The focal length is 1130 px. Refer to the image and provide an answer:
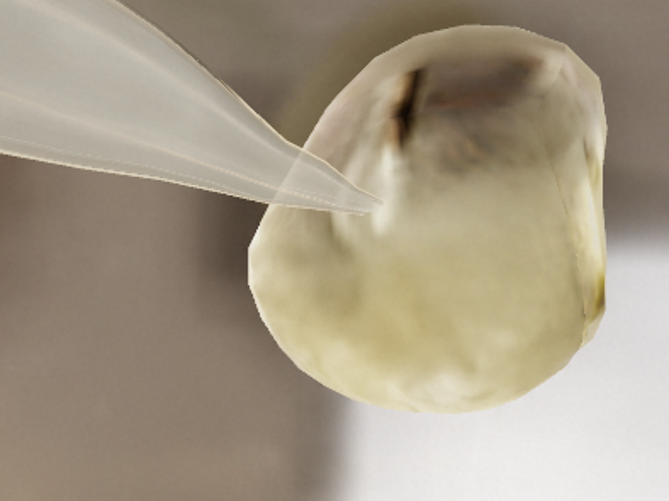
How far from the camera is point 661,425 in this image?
0.21 meters

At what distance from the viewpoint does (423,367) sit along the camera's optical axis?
155 millimetres

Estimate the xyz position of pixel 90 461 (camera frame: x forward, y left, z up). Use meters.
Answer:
(0.214, 0.046, -0.040)

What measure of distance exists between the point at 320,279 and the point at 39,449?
0.09m

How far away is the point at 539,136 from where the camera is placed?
15.2cm

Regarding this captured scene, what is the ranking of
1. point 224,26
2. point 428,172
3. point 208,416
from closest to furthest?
point 428,172 → point 224,26 → point 208,416

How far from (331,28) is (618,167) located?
56 mm

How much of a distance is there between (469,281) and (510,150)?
0.02 metres

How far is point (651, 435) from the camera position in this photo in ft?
0.71

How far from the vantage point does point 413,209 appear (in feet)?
0.49

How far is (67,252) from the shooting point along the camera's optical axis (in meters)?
0.20

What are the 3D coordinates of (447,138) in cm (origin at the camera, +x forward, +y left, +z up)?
(15.1, -1.5, 1.5)

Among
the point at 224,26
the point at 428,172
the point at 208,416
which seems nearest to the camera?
the point at 428,172

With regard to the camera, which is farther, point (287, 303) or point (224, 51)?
point (224, 51)

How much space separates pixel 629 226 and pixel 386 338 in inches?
2.69

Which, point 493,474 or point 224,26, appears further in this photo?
point 493,474

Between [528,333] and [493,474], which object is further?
[493,474]

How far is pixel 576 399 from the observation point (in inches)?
8.38

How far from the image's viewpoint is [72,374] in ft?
0.69

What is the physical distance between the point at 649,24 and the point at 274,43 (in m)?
0.06

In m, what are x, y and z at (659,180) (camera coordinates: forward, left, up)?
(0.201, -0.056, 0.012)

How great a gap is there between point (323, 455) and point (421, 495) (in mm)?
20

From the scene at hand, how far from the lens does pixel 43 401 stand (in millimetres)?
210
